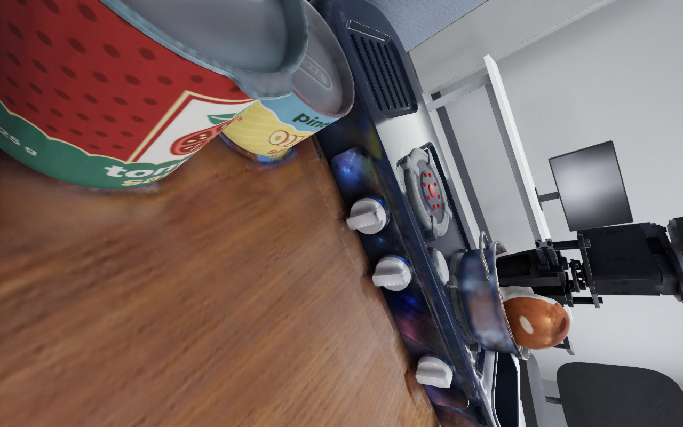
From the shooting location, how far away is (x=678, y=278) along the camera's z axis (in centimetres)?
17.2

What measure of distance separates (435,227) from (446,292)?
5.6 cm

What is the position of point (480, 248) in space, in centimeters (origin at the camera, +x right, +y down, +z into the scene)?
(10.8, 2.7, 21.1)

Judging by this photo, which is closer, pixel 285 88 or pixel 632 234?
pixel 285 88

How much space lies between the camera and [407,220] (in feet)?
0.647

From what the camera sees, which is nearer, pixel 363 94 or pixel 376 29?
pixel 363 94

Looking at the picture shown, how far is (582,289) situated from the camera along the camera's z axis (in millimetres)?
212

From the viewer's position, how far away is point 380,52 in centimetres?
24.1

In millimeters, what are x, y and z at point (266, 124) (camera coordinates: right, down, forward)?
(-37, -44, 135)

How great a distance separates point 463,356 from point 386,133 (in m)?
0.185

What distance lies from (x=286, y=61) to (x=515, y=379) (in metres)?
0.411

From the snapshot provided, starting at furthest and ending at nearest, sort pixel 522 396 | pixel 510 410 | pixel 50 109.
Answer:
1. pixel 522 396
2. pixel 510 410
3. pixel 50 109

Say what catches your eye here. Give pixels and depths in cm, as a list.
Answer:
- metal pot (477, 309): 21.5 cm

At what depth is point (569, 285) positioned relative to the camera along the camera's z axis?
0.228 m

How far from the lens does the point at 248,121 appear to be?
13.5 cm

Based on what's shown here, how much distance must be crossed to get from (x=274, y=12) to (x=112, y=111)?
0.173 ft

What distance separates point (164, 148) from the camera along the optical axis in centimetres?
8.0

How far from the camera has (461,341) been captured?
0.218m
